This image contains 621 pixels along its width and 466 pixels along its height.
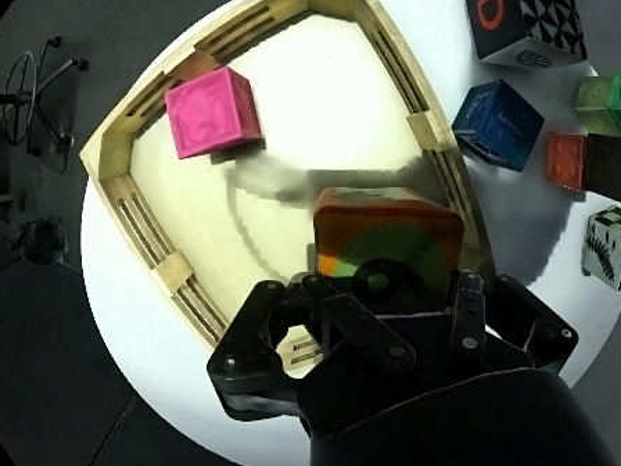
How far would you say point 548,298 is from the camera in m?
0.252

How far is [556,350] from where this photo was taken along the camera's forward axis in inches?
2.47

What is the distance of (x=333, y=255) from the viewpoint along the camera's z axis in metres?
0.126

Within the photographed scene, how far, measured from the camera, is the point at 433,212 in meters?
0.124

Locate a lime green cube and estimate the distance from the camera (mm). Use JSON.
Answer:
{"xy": [589, 115], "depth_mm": 153}

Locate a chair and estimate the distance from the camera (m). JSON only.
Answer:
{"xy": [43, 121], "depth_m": 0.793}

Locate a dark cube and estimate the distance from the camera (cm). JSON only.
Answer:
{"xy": [617, 160], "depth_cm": 10.5}

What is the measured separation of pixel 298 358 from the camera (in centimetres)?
26.0

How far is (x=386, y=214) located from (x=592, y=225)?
1.059ft

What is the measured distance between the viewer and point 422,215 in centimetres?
12.3

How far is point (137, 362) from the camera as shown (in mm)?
352

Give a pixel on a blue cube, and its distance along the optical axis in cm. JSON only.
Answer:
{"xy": [503, 131], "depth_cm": 15.1}

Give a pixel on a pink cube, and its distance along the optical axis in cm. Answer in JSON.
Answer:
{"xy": [215, 121], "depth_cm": 16.5}

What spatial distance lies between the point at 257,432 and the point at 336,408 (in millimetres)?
469

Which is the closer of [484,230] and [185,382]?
[484,230]

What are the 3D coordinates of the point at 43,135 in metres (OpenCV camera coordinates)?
(-1.626, -0.579, 0.957)

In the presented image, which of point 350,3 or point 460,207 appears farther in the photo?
point 460,207

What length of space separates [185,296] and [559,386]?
27.9cm

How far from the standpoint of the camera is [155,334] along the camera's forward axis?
31.8cm

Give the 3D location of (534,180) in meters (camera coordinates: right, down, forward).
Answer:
(0.234, -0.055, 0.206)

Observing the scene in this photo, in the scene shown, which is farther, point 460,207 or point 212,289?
point 212,289

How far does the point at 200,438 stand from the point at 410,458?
642mm
